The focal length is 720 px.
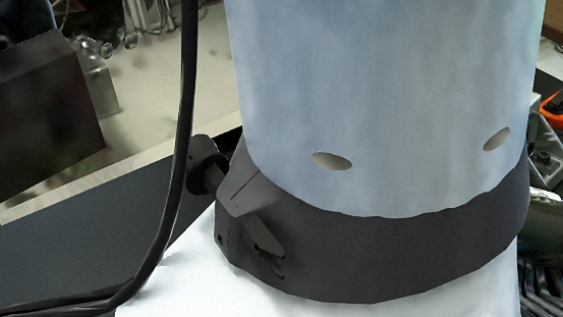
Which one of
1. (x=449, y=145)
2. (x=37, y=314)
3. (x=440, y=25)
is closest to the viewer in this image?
(x=440, y=25)

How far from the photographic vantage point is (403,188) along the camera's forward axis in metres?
0.23

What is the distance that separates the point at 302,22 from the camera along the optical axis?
202 millimetres

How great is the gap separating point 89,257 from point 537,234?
12.26 inches

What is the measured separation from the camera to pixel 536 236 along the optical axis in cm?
43.4

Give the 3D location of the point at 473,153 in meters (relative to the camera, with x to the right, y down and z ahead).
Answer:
(0.063, -0.002, 0.232)

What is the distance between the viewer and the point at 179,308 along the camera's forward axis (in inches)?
11.38

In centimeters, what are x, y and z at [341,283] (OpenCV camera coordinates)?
(2.1, 4.4, 25.2)

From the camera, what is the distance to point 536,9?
0.21 metres

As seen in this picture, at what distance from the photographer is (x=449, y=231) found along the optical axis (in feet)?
0.81

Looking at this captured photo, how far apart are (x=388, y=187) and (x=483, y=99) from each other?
41 millimetres

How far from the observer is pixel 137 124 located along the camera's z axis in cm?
197.2

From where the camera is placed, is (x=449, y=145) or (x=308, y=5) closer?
(x=308, y=5)

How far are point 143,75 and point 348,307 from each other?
199.7 cm

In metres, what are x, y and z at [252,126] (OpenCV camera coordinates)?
(-0.010, -0.011, 0.255)

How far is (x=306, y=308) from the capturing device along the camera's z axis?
0.858 ft

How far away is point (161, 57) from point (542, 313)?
1956 mm

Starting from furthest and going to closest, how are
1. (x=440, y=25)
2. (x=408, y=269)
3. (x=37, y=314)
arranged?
(x=37, y=314) → (x=408, y=269) → (x=440, y=25)

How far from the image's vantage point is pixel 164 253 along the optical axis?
32.7 cm

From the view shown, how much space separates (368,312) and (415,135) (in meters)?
0.07

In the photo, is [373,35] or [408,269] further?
[408,269]

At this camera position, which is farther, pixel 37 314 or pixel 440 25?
pixel 37 314

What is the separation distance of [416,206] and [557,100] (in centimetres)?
38.9
